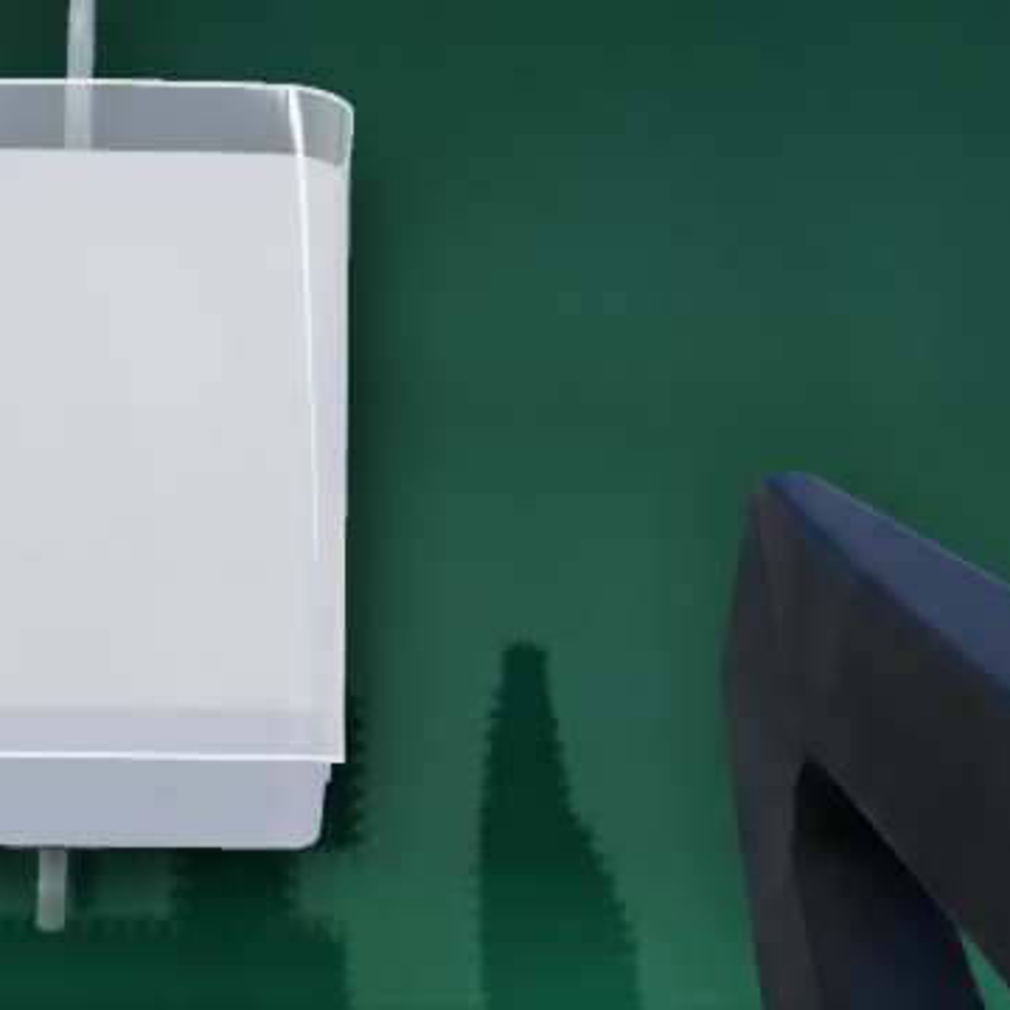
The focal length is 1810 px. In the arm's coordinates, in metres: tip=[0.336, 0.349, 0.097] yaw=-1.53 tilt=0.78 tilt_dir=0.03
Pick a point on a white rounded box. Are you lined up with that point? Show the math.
White rounded box: at (29, 405)
Where the gripper would land if lowered straight down: (163, 634)
Offset right in the picture ≈ -0.009 m
Offset up in the picture ≈ 0.015 m
Picture right, in the arm's axes = (cos(yaw), sin(yaw)) = (cos(-1.53), sin(-1.53)) = (0.041, -0.999)
Picture up, in the arm's axes = (-sin(yaw), cos(yaw)) = (0.999, 0.041)
Move = offset right * picture right + offset up * picture up = -0.009 * (0.041, -0.999) + 0.015 * (0.999, 0.041) = (0.015, 0.010) m
New position = tip + move = (0.336, 0.349) + (0.015, 0.010) = (0.351, 0.359) m
Length of the move = sqrt(0.015^2 + 0.010^2) = 0.018 m
Lined up (within 0.02 m)? 0.018 < 0.02, so yes
